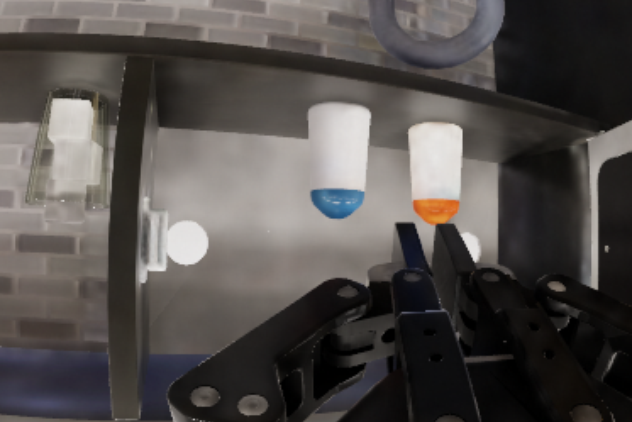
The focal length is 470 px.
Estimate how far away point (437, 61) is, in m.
0.268
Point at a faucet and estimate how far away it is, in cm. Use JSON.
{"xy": [495, 4], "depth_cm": 25.5}
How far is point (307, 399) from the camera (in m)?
0.106
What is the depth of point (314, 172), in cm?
24.3
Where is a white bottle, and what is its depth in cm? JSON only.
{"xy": [437, 144], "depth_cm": 26.9}
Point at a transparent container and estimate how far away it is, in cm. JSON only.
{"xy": [83, 138], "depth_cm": 20.4}
